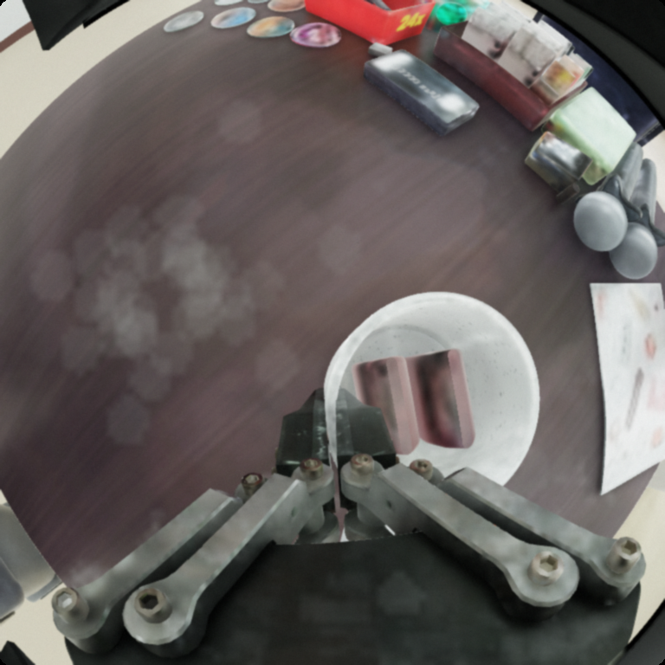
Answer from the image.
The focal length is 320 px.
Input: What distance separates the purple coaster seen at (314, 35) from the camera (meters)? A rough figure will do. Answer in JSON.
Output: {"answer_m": 0.26}
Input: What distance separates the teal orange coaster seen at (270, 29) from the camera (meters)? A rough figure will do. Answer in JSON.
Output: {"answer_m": 0.26}
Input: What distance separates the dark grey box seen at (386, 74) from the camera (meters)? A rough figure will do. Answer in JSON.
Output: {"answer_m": 0.23}
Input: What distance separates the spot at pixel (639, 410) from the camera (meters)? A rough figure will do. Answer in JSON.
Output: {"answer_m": 0.22}
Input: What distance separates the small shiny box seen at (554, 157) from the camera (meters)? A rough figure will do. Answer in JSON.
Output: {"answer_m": 0.22}
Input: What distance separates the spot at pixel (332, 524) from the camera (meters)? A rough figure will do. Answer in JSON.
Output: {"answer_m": 0.07}
